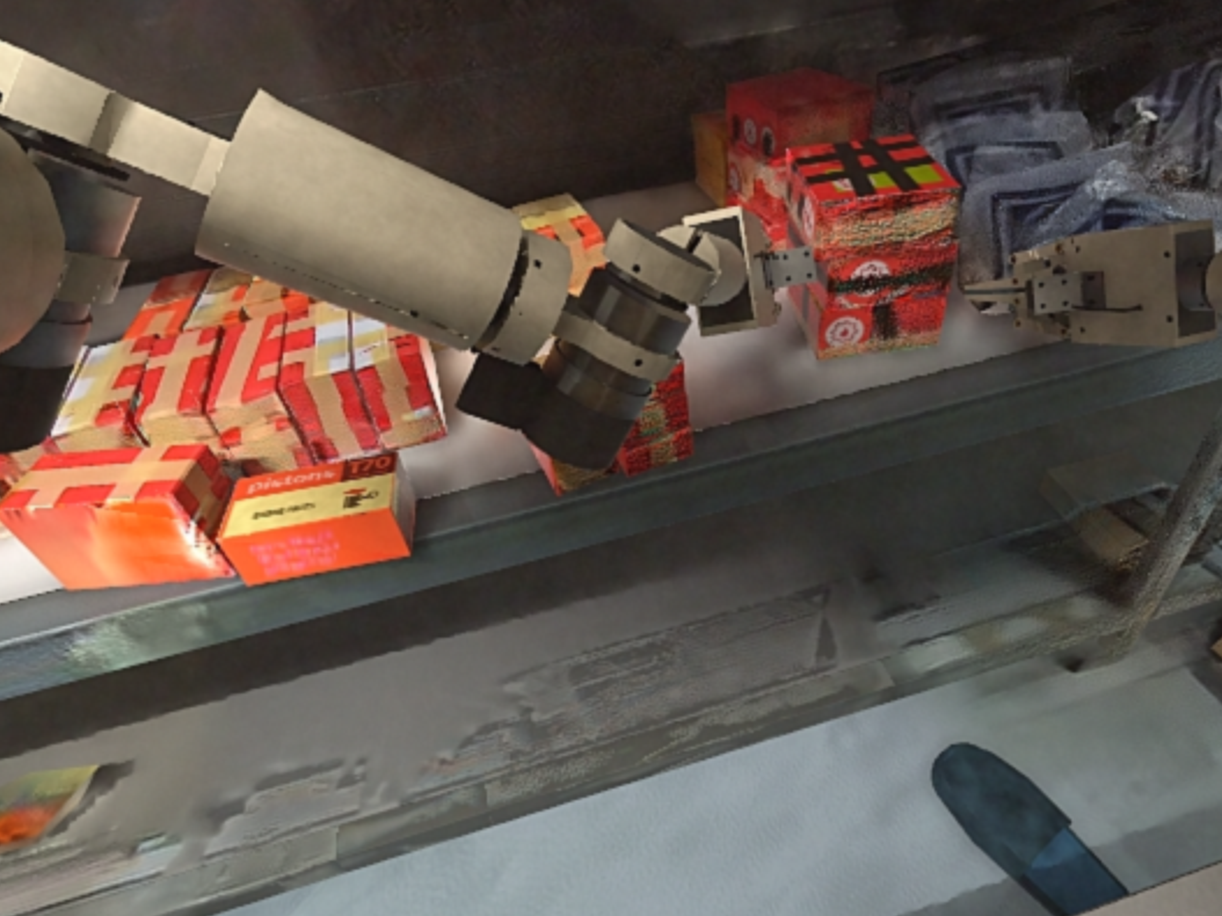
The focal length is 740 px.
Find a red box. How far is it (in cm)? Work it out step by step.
Position in the image: (835, 186)
Edges: (786, 206), (961, 188)
Apparent size = √((961 − 786)² + (206 − 188)²) = 176 px
Real size ≈ 15.6 cm
Depth = focal length × real size ÷ apparent size = 740 × 15.6 ÷ 176 = 65.6 cm
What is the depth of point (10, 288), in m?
0.19
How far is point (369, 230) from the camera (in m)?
0.29
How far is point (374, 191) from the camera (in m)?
0.29
